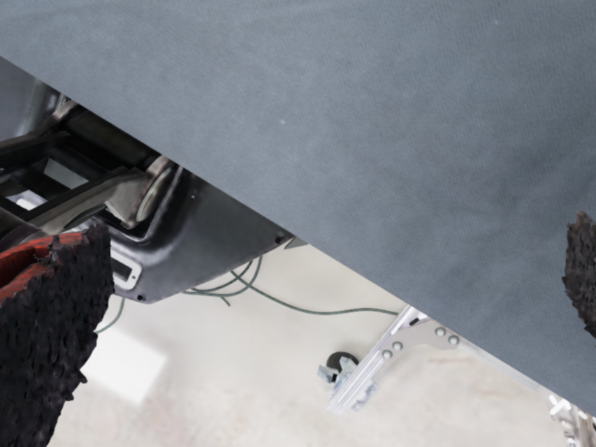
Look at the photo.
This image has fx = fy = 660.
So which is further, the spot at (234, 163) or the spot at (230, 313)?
The spot at (230, 313).
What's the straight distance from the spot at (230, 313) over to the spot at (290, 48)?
1295 millimeters.
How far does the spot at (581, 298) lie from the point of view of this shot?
91 millimeters.
